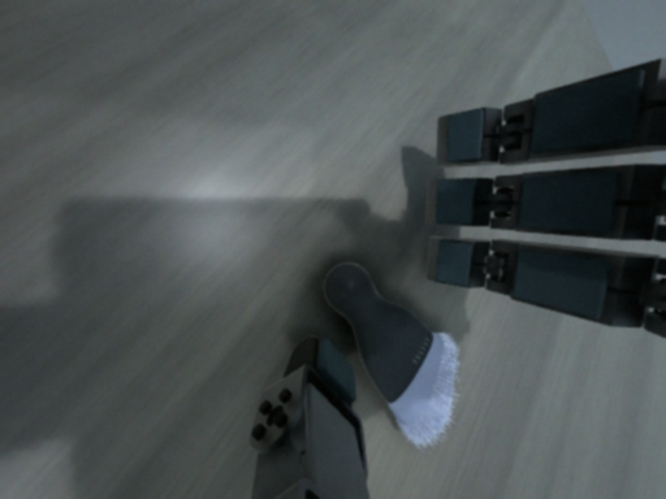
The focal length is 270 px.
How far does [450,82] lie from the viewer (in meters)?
0.20

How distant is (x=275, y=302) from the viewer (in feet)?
0.41

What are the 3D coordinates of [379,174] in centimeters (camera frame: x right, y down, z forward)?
(2.7, -4.3, 15.9)

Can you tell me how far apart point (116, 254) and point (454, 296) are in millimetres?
179

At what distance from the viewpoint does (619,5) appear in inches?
27.96

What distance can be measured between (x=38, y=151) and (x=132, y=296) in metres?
0.06

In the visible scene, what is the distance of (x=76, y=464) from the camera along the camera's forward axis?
0.300ft

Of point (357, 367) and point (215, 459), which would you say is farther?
point (357, 367)

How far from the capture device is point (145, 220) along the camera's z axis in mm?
106

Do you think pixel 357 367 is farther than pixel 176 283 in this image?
Yes

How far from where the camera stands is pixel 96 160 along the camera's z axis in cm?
10.1

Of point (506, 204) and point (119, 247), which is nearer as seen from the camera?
point (119, 247)

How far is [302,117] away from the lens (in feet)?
0.46

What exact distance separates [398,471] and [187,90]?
213 millimetres

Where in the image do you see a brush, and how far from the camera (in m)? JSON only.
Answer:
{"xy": [410, 361], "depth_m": 0.140}

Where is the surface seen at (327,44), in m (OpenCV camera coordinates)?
(-0.003, -0.112, 0.150)

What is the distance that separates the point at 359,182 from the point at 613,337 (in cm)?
32.2

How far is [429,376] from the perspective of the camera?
142mm
